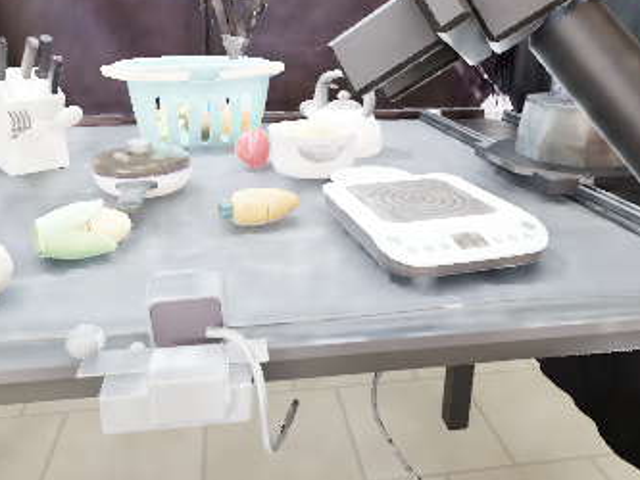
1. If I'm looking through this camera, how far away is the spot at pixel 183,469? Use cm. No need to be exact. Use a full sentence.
Measured from the camera, the spot at pixel 183,469 is 124 cm away.
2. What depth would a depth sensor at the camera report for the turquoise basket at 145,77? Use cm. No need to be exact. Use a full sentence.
The estimated depth of the turquoise basket at 145,77 from the camera is 72 cm.
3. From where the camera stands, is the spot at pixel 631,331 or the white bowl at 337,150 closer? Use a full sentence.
Comparing the spot at pixel 631,331 with the white bowl at 337,150, the nearer to the camera is the spot at pixel 631,331.
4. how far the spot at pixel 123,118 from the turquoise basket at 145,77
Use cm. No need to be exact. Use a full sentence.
The spot at pixel 123,118 and the turquoise basket at 145,77 are 28 cm apart.
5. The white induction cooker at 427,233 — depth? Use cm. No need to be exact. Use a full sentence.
The distance between the lens and the white induction cooker at 427,233 is 44 cm.
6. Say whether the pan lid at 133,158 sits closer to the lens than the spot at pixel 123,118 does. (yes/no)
yes
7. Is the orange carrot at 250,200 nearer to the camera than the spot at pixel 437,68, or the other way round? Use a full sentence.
Of the two, the spot at pixel 437,68 and the orange carrot at 250,200, the one nearest the camera is the spot at pixel 437,68.
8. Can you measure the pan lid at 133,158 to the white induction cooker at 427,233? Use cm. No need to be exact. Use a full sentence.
The real-world distance between the pan lid at 133,158 and the white induction cooker at 427,233 is approximately 35 cm.
